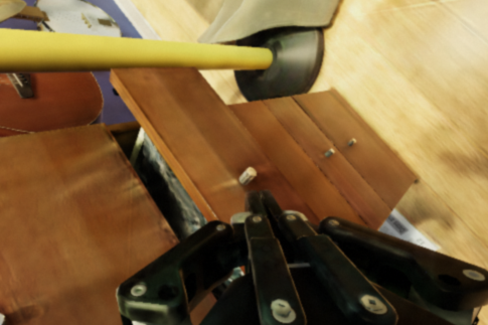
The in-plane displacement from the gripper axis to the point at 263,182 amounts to 3 cm right and 3 cm down.
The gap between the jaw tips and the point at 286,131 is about 41 cm.
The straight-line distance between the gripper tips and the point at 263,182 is 12 cm.
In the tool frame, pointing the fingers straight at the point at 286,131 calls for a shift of 14 cm right and 2 cm down.
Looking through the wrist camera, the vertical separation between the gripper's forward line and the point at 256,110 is 2 cm up.
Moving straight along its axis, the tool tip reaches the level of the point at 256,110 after 39 cm.
